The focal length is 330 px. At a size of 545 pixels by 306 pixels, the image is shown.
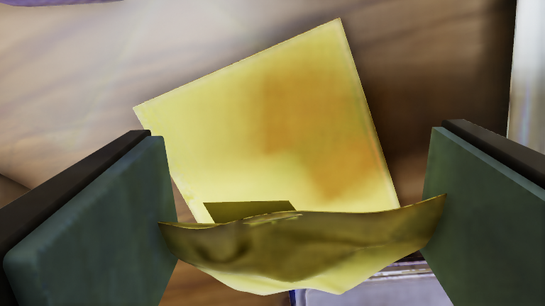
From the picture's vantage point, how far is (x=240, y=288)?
0.081 m

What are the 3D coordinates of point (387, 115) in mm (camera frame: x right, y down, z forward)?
(42, -14, 120)

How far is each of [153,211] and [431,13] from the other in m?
0.105

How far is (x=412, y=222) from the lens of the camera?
6.0 cm

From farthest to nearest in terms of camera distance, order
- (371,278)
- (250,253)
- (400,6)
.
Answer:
(371,278) > (400,6) > (250,253)

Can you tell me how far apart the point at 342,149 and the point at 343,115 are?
0.013 metres

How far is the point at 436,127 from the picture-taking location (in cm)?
6.4

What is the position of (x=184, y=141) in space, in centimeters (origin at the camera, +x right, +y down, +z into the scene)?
(-3.2, -0.4, 11.8)

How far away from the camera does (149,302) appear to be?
57 millimetres

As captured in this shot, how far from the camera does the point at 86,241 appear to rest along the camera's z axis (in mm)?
40

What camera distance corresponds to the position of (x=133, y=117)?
0.401 ft

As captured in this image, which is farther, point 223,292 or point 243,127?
point 223,292

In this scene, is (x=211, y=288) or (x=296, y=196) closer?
(x=296, y=196)

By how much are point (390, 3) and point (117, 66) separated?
0.314 ft

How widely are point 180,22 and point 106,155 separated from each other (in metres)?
0.072

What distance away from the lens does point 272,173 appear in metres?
0.122

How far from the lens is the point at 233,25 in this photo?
4.32 inches
